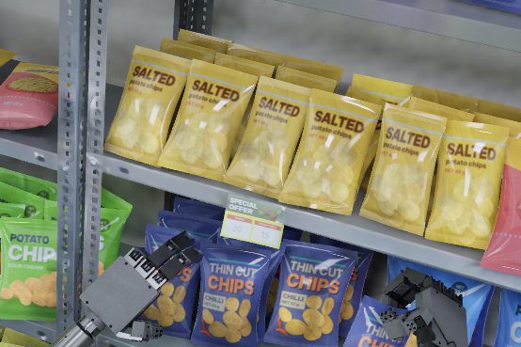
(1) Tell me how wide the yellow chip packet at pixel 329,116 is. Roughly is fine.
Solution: 0.1 metres
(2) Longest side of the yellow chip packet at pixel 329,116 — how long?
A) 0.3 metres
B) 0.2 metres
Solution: B
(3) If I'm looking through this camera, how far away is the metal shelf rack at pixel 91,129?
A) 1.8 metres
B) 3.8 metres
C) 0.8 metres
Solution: A
